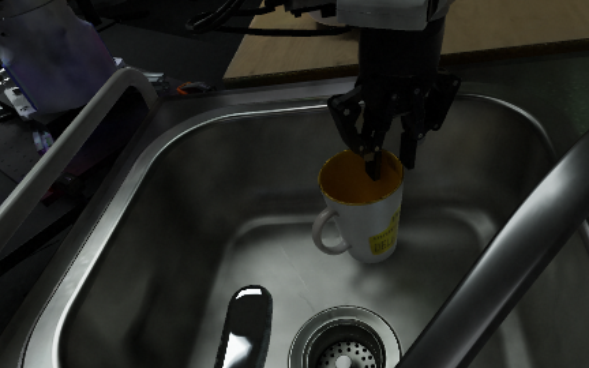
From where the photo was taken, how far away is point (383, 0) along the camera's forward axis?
11.58 inches

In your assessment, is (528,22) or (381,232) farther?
(528,22)

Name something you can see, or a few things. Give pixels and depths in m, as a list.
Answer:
- sink strainer (344,345): 0.478 m

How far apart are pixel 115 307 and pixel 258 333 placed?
0.28 m

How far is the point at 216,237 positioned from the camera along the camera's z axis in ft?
1.94

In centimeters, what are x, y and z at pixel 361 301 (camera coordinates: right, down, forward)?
(7.6, 13.2, 48.0)

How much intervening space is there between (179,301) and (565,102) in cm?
46.8

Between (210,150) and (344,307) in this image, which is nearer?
(344,307)

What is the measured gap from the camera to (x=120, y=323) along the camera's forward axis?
421mm

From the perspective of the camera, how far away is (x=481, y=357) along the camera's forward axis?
40.4 centimetres

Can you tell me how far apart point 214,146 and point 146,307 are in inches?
8.14

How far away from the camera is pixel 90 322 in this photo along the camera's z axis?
0.38 metres

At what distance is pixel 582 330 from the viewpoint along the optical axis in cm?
31.5

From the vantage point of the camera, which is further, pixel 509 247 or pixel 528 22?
pixel 528 22

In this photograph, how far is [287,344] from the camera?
463mm

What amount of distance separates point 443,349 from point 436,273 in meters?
0.31

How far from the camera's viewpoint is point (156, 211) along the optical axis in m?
0.49

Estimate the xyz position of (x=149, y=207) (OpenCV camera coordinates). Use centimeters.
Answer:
(-15.5, 2.6, 48.1)
